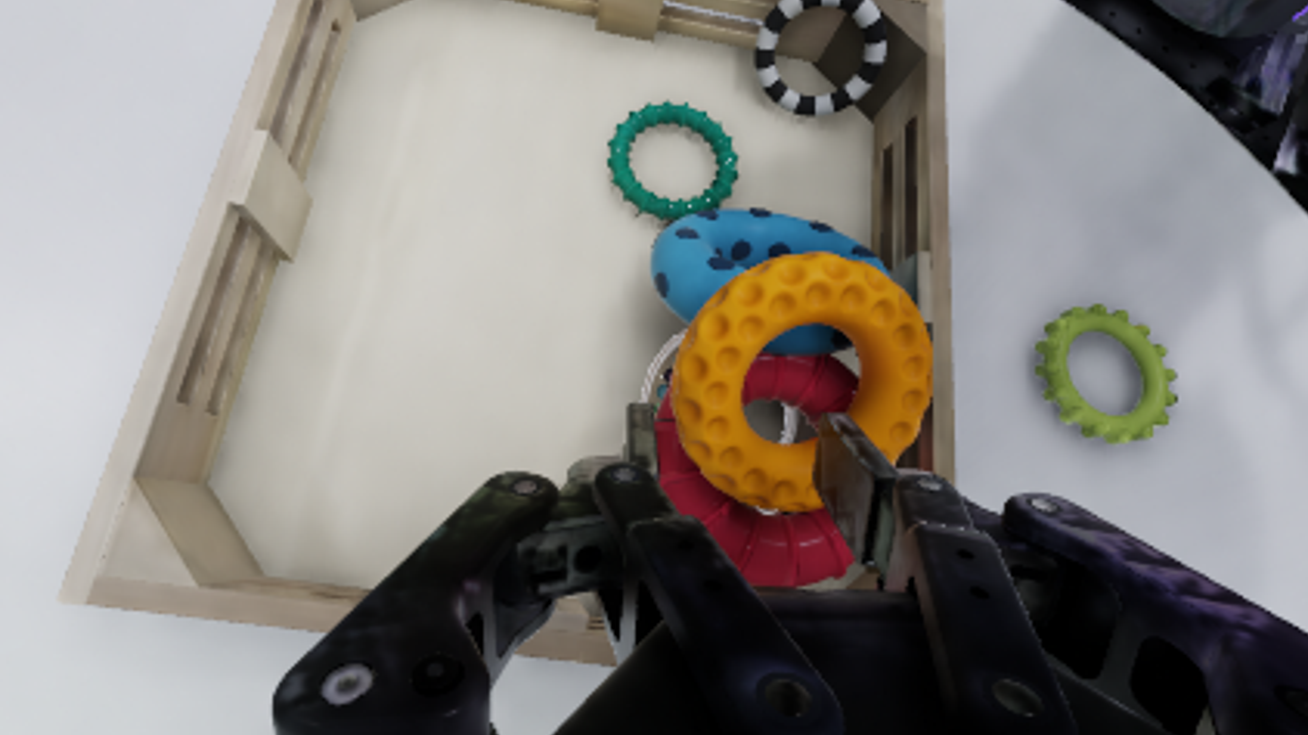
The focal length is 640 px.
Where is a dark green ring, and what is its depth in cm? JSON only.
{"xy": [615, 147], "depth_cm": 29.9}
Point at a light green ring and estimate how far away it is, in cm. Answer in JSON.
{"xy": [1058, 336], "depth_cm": 30.4}
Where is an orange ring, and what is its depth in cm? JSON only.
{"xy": [733, 351], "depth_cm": 19.4}
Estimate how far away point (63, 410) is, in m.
0.248
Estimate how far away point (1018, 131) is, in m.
0.349
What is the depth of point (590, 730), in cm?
7.2
